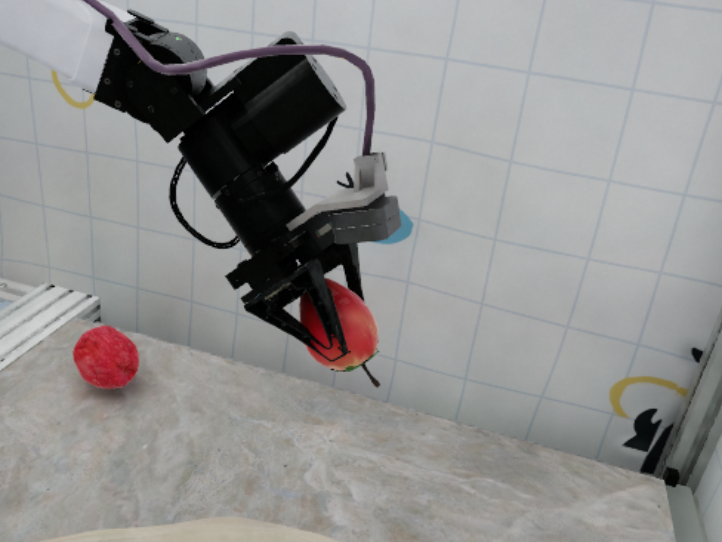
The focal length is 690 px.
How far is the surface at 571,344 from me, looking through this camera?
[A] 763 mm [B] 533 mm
A

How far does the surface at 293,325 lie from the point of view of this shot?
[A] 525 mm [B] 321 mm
A

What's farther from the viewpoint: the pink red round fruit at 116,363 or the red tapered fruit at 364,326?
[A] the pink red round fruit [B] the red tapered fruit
A

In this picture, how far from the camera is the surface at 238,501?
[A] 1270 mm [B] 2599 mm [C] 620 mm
C

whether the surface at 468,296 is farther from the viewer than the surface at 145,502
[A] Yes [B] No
A

